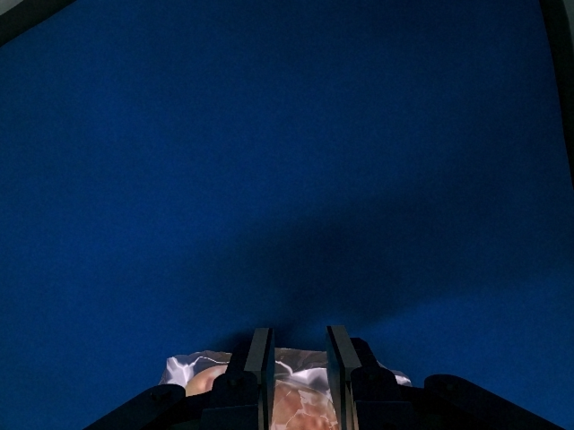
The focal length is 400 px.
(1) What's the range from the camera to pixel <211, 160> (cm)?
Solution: 14.1 cm
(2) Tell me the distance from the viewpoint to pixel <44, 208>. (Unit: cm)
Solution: 14.7 cm
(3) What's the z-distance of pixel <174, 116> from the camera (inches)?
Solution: 5.3 in
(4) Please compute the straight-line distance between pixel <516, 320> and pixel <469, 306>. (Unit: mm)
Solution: 24 mm
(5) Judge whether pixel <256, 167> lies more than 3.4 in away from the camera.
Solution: yep
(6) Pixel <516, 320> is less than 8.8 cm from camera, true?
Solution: nope
